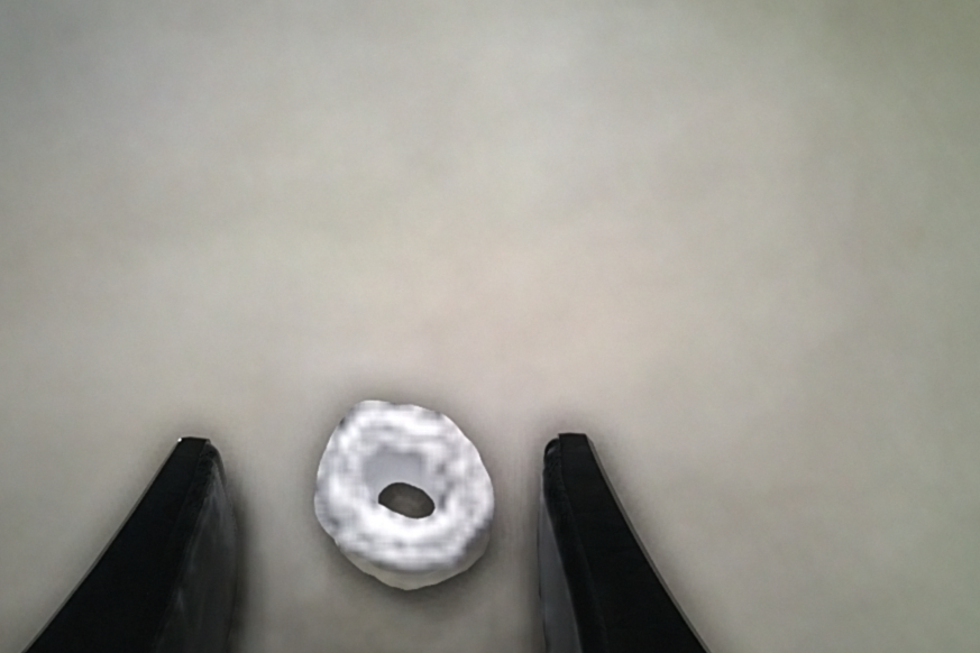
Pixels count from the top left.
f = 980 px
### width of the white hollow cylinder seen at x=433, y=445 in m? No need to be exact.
0.02 m.

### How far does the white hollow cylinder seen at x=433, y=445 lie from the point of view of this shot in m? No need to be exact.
0.11 m.

